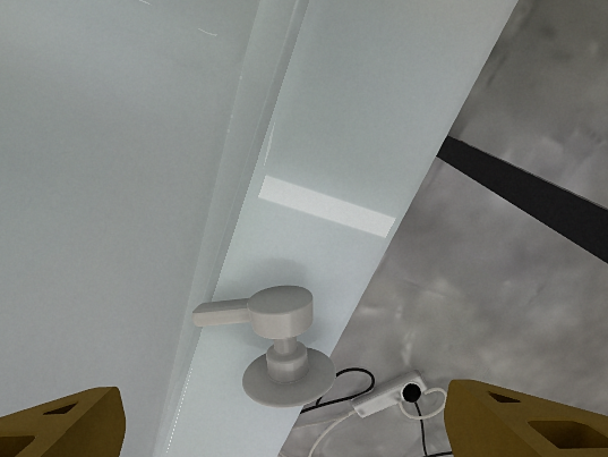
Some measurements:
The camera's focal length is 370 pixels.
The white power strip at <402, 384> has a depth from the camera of 38.3 inches.
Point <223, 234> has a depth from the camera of 6.5 inches.
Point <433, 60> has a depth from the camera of 5.3 inches.
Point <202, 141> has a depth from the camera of 17.0 inches.
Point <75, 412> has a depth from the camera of 2.8 inches.
